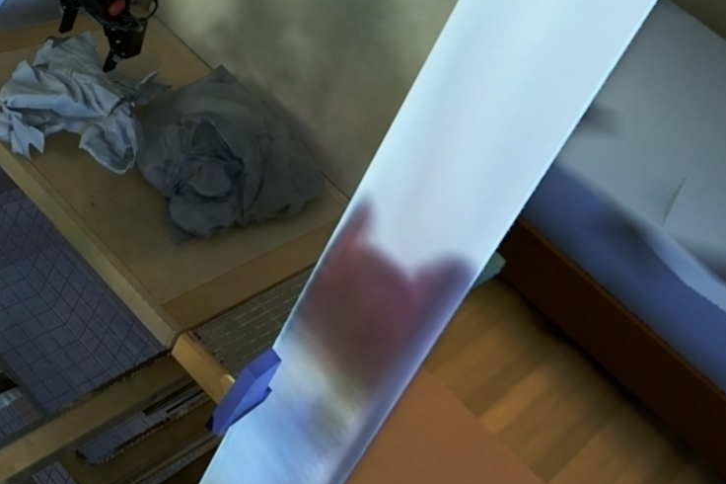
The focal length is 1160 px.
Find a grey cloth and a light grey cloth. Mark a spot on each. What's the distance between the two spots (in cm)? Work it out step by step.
Grey cloth: at (227, 135), depth: about 161.5 cm
Light grey cloth: at (79, 101), depth: about 159.7 cm
Gap in the image plane: about 20.7 cm
Depth gap = 161.5 - 159.7 = 1.8 cm
Straight-line distance = sqrt(gap in the image plane^2 + depth gap^2) = sqrt(20.7^2 + 1.8^2) = 20.8 cm
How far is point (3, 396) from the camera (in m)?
1.643
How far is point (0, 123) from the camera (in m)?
1.617
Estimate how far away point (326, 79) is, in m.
1.859
